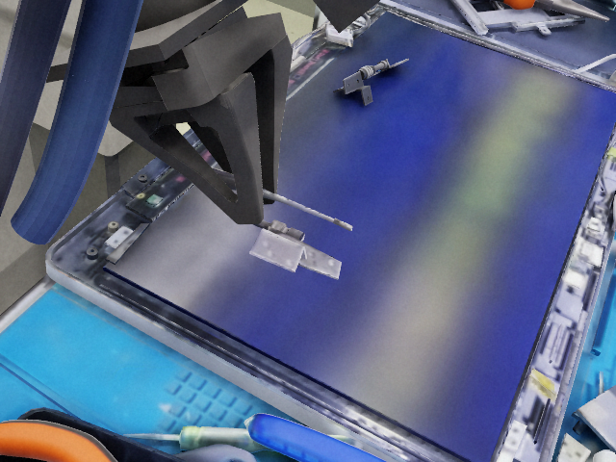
* **shallower of the surface at [302, 119] and the hanging blue hose at [73, 154]:** hanging blue hose at [73, 154]
* **the silver metal hinge bracket at [354, 83] camera range (centimetres):** 49
* **the surface at [326, 113]-the surface at [193, 394] closer to camera:** surface at [193, 394]
